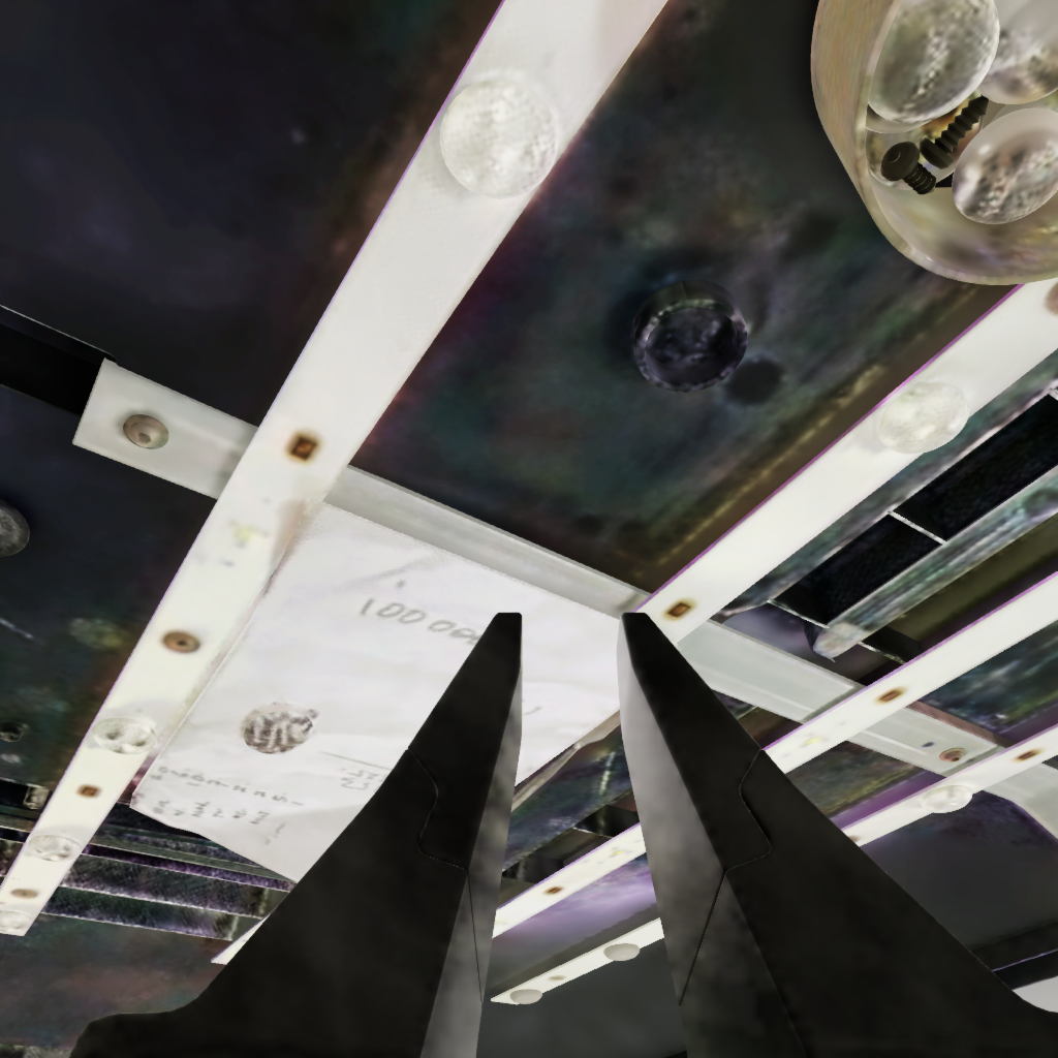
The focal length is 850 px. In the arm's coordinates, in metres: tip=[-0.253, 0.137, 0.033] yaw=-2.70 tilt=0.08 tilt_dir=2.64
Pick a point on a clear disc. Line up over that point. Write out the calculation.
Clear disc: pixel (1024, 164)
Spot straight below the gripper: (551, 446)
Gap right in the image ≈ 0.061 m
Gap up in the image ≈ 0.060 m
Image right, in the arm's axes = (cos(yaw), sin(yaw)) = (cos(-2.70), sin(-2.70)) = (-0.904, -0.427)
Image up, in the arm's axes = (-sin(yaw), cos(yaw)) = (0.427, -0.904)
Move = gap right · image right + gap up · image up = 0.061 · (-0.904, -0.427) + 0.060 · (0.427, -0.904) = (-0.030, -0.080) m
Target = tip + move = (-0.253, 0.137) + (-0.030, -0.080) = (-0.283, 0.057) m
Distance to move = √((-0.030)² + (-0.080)²) = 0.085 m
Lined up before the move (within 0.02 m)? 0.085 ≥ 0.02, so no
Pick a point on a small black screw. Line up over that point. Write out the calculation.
Small black screw: pixel (899, 154)
Spot straight below the gripper: (551, 446)
Gap right in the image ≈ 0.044 m
Gap up in the image ≈ 0.061 m
Image right, in the arm's axes = (cos(yaw), sin(yaw)) = (cos(-2.70), sin(-2.70)) = (-0.904, -0.427)
Image up, in the arm's axes = (-sin(yaw), cos(yaw)) = (0.427, -0.904)
Move = gap right · image right + gap up · image up = 0.044 · (-0.904, -0.427) + 0.061 · (0.427, -0.904) = (-0.014, -0.074) m
Target = tip + move = (-0.253, 0.137) + (-0.014, -0.074) = (-0.267, 0.063) m
Distance to move = √((-0.014)² + (-0.074)²) = 0.075 m
Lined up before the move (within 0.02 m)? 0.075 ≥ 0.02, so no
